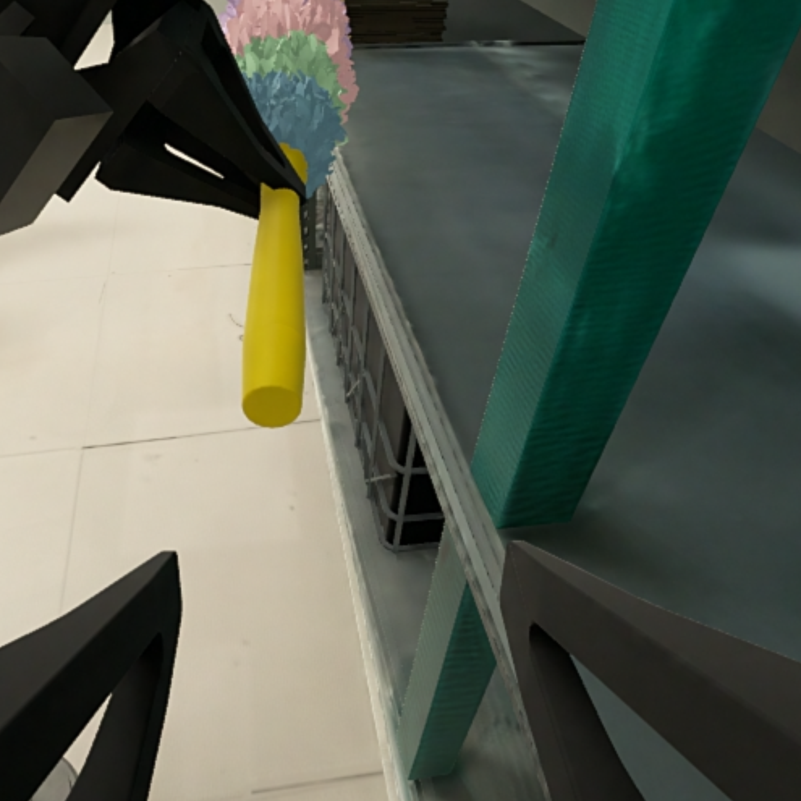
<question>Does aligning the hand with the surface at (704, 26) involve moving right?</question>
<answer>Yes.</answer>
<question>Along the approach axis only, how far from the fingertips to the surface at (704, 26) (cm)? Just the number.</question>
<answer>12.9</answer>
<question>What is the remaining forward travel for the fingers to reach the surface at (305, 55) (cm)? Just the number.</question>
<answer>26.3</answer>
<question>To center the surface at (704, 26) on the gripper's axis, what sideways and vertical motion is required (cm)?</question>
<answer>right by 11.7, up by 10.7</answer>
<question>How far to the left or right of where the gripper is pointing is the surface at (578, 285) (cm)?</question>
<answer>right by 10.5</answer>
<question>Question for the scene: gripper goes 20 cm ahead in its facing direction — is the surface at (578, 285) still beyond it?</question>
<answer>No.</answer>
